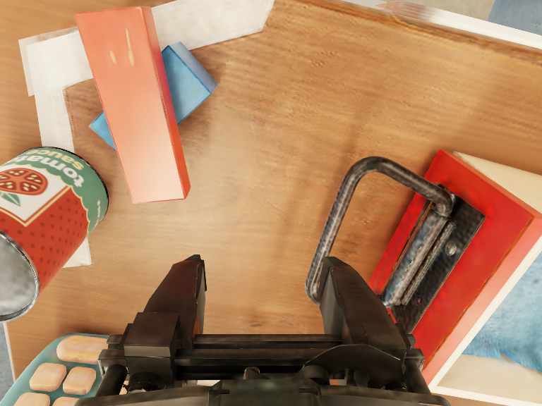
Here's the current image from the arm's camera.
What's the z-distance of the blue block at x=196, y=83 from the camera?
[A] 3.6 inches
[B] 6.7 inches
B
The spot at pixel x=480, y=403 farther than the red block at x=145, y=139 by?
[A] 3.2 inches
[B] 6.7 inches
B
What's the depth to the spot at pixel x=339, y=157?
[A] 15.6 inches
[B] 8.6 inches
B
Which has the larger depth value, the spot at pixel x=0, y=142 or the spot at pixel x=286, y=277?
[A] the spot at pixel x=286, y=277
[B] the spot at pixel x=0, y=142
A
Please tell me the depth of the spot at pixel x=355, y=237 as seen from the camera.
[A] 9.7 inches
[B] 16.2 inches
A
Say which is more distant from the camera: the spot at pixel x=116, y=43 or the spot at pixel x=346, y=335.
[A] the spot at pixel x=116, y=43
[B] the spot at pixel x=346, y=335
A
If you stretched a string from the spot at pixel x=339, y=157 straight to the spot at pixel x=286, y=277, how long would it be?
[A] 3.9 inches
[B] 6.0 inches
A
